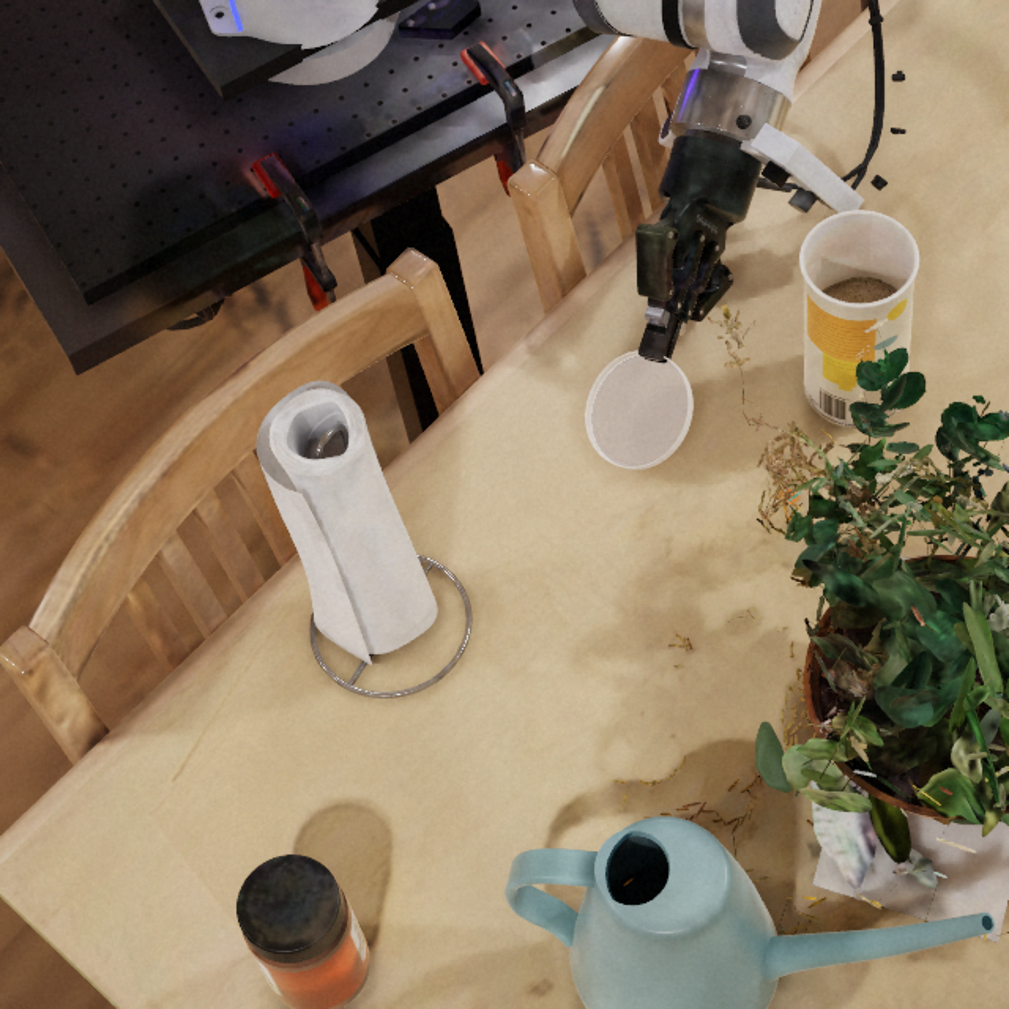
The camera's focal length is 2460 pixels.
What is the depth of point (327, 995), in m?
1.732
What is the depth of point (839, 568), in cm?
164.6
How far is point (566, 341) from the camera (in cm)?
203.7
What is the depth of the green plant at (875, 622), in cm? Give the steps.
True size: about 34.6 cm
Edge pixels: (875, 361), (875, 849)
Apparent size = 849 - 361 = 488 px
Depth = focal length * true size / apparent size = 2460 * 34.6 / 488 = 174.4 cm
